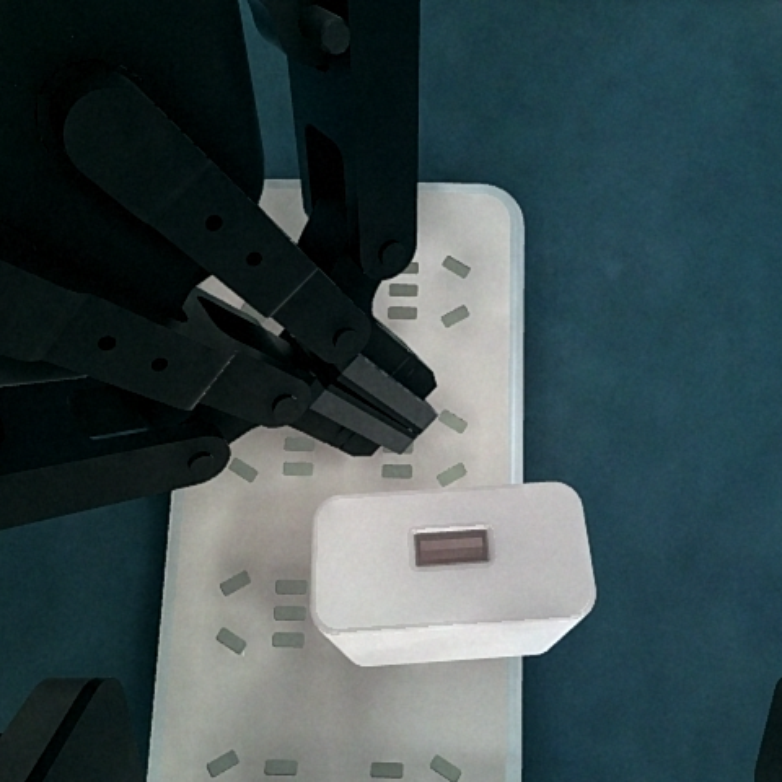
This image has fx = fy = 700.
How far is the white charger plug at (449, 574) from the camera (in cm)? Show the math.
True size ≈ 5.0 cm
Edges: (311, 583), (591, 565)
Size in the image = √((591 − 311)² + (583 − 565)²) = 281 px
Depth = focal length × true size ÷ size in the image = 700 × 5.0 ÷ 281 = 12.5 cm
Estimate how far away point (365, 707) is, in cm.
17.3
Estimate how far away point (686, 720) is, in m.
0.20
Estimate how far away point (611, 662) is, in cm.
20.3
